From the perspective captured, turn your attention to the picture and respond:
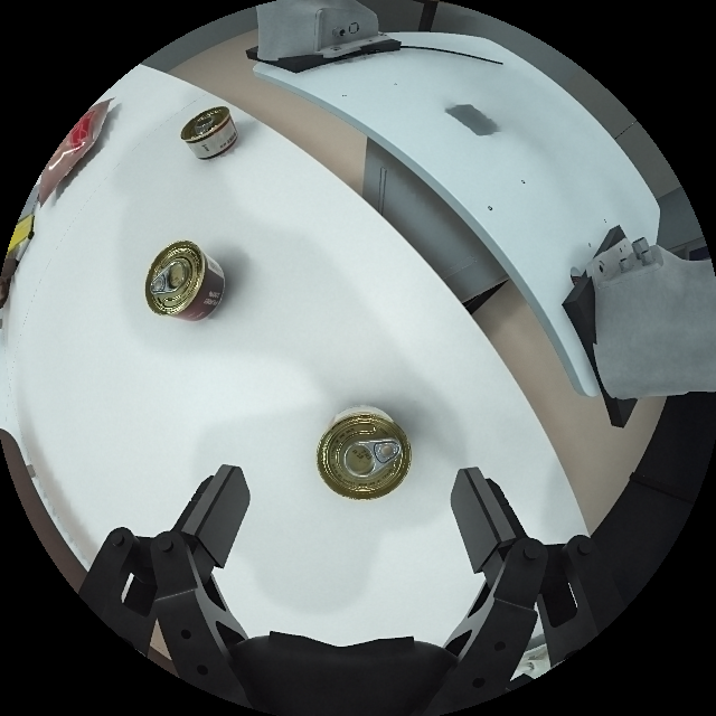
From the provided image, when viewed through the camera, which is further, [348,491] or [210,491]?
[348,491]

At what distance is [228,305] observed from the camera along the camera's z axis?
0.547 ft

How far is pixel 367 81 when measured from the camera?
185mm

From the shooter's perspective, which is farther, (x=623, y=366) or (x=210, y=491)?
(x=623, y=366)

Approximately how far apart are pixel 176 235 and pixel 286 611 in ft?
1.260

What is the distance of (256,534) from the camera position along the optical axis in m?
0.163

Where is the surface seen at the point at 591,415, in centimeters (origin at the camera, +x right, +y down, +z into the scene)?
(132.6, 32.8, 97.6)

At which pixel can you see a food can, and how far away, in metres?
(212, 128), 0.135 metres

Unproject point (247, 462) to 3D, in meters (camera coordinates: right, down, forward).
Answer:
(-0.082, 0.078, 0.165)

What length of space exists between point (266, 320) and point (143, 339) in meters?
0.122

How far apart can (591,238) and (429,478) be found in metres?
0.333

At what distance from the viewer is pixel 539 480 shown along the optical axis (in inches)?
6.84

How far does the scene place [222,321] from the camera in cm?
16.6

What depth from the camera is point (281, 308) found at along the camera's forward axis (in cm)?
16.8

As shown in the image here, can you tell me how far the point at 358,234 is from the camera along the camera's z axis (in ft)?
0.563

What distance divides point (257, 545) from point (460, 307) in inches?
10.06

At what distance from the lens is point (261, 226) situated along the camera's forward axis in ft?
0.554

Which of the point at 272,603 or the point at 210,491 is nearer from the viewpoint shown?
the point at 210,491
